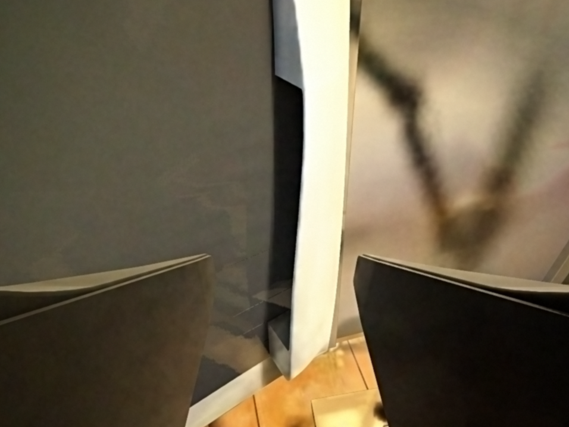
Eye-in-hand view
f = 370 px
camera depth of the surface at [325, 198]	0.138 meters
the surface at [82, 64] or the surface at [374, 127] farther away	the surface at [374, 127]
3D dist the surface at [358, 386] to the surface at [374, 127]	0.842 meters
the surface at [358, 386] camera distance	1.182 meters
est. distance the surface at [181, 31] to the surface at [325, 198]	0.073 meters
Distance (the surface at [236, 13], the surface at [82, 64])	0.044 meters
